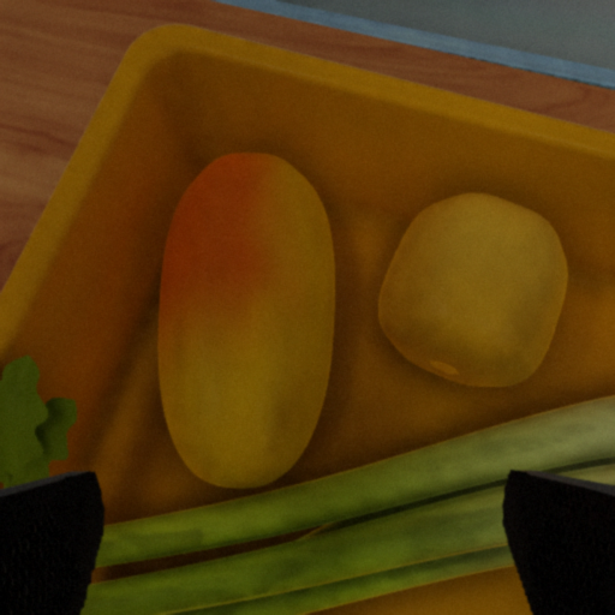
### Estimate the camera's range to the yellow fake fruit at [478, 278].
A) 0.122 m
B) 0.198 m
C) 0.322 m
B)

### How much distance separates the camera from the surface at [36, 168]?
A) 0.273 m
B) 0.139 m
A)

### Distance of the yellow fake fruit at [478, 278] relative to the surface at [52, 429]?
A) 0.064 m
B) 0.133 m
B)

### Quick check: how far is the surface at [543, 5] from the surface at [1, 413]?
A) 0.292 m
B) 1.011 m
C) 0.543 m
A)

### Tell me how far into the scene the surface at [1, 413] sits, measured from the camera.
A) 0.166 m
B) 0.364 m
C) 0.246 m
A)

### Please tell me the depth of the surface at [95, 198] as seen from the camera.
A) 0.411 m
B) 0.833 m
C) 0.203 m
C)

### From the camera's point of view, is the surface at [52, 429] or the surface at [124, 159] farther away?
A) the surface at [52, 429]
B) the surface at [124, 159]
B)

